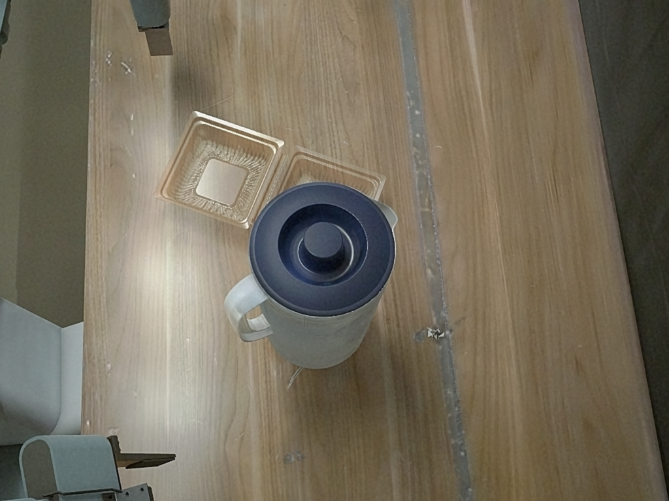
Q1. Estimate the camera's range to the pitcher at (320, 347). Measure in m.
A1. 1.27 m

Q2. Of the surface at (308, 66) and the surface at (293, 240), is the latter farther from the camera? Write 1 for yes and 0 for no.
A2. 0

Q3. Which one is closer to the lens, the surface at (121, 251) or the surface at (377, 276), in this image?
A3. The surface at (377, 276)

Q4. How far from the camera would you say the surface at (602, 436) is? Measure in m.
A4. 1.38 m

Q5. If I'm looking through this camera, how far away is the surface at (424, 303)? Measure in m.
A5. 1.44 m

